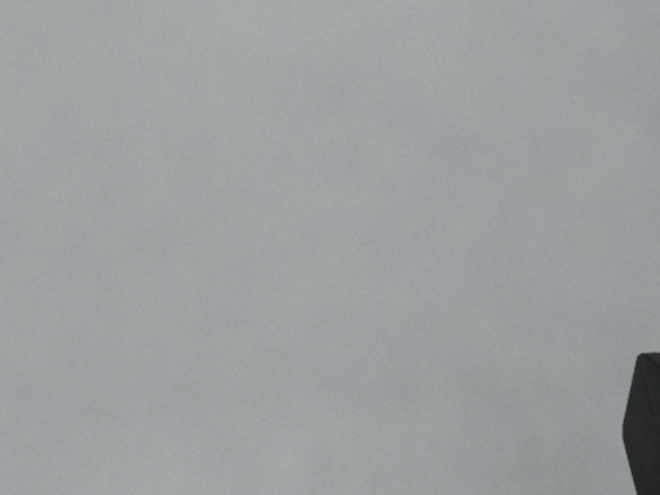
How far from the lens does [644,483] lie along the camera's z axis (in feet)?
0.39

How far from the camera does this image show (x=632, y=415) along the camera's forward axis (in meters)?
0.12

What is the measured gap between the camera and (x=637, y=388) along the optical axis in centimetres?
11.8

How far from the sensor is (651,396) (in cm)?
11.4

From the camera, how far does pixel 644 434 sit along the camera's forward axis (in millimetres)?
117
